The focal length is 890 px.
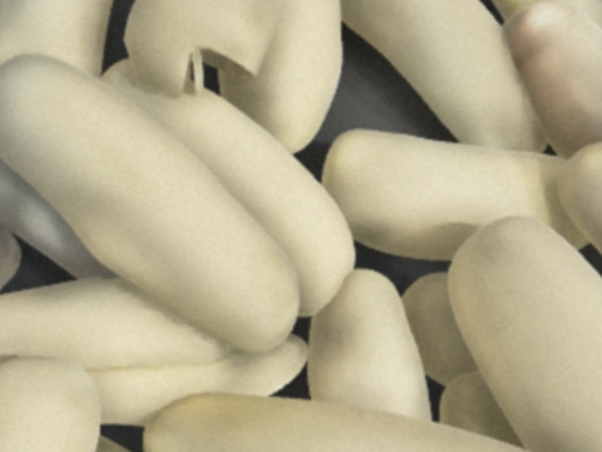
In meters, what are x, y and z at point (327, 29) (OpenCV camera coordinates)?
(0.007, -0.051, 0.227)

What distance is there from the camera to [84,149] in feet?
0.595

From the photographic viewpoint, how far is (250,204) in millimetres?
203

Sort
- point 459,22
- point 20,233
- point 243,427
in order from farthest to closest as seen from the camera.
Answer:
point 459,22, point 20,233, point 243,427

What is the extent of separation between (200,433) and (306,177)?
0.208 ft

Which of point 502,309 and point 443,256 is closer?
point 502,309

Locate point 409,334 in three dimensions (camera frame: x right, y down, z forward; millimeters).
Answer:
(25, 25, 206)

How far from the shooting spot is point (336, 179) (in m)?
0.216

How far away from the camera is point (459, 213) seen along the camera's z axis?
0.213m

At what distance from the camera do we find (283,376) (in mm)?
203

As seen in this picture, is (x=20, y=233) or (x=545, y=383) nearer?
(x=545, y=383)

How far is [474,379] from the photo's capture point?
204 mm

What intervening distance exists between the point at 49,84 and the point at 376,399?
97 millimetres

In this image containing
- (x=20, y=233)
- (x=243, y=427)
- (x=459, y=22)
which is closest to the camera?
(x=243, y=427)

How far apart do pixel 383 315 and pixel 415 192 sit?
31 millimetres

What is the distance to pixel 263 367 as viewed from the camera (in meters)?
0.200

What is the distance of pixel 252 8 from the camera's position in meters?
0.203

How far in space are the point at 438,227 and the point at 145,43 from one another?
0.267 feet

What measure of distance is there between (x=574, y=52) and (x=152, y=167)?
11.5 centimetres

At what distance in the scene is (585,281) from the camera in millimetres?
184

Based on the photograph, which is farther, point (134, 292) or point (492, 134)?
point (492, 134)

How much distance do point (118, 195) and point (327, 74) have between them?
2.81 inches

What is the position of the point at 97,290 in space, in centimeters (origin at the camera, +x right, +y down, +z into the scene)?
(-4.4, 1.4, 19.5)
